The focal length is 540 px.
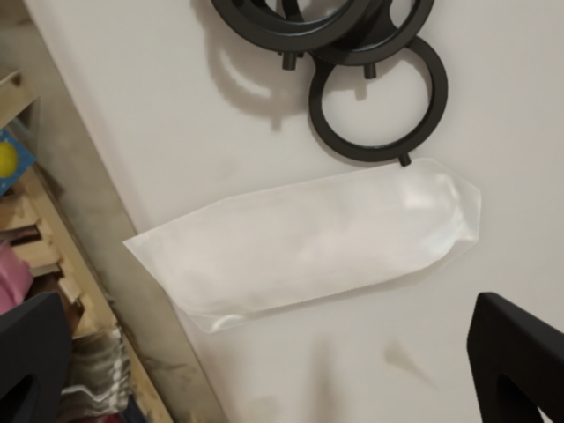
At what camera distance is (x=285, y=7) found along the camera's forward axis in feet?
0.611

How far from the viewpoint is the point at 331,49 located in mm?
195

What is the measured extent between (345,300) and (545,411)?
0.200 m

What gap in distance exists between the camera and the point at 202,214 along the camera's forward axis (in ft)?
0.812

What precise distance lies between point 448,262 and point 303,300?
7.3 centimetres

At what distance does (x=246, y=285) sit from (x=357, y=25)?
12.3cm

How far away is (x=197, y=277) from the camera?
247 mm

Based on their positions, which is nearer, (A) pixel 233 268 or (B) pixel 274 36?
(B) pixel 274 36

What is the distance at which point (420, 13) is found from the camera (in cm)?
19.3

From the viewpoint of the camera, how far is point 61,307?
0.102 m

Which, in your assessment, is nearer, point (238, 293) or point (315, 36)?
point (315, 36)

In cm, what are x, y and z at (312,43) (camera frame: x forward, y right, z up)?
(17.2, 1.0, 5.3)

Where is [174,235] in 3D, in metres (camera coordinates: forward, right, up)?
(0.252, -0.050, -0.011)

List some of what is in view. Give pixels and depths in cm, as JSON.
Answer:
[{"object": "white translucent bag", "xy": [431, 216], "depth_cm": 23.2}, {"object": "ring strip", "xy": [320, 72], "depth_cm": 20.9}]

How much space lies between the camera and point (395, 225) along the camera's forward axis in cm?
23.3

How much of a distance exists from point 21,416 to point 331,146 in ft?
0.531

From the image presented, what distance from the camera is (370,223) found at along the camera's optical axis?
0.233 m

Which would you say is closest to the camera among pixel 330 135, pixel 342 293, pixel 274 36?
pixel 274 36
